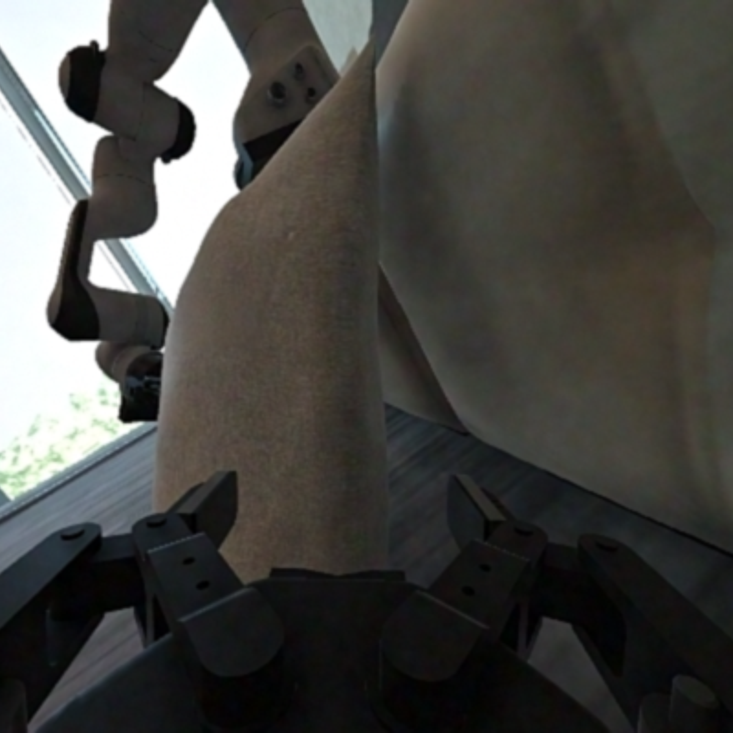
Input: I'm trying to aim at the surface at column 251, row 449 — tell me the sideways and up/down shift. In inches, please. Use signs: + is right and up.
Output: (-2.0, 0.0)
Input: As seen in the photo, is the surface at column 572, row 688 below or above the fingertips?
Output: below
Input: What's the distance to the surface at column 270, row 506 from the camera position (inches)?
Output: 7.6
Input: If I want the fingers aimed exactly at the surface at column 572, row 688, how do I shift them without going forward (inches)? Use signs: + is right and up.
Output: (5.0, -5.2)
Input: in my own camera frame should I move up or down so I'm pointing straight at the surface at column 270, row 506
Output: down
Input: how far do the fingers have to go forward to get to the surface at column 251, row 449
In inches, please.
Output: 1.9
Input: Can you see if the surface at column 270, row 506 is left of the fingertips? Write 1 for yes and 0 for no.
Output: 1
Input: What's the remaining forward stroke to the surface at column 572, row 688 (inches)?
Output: 1.5
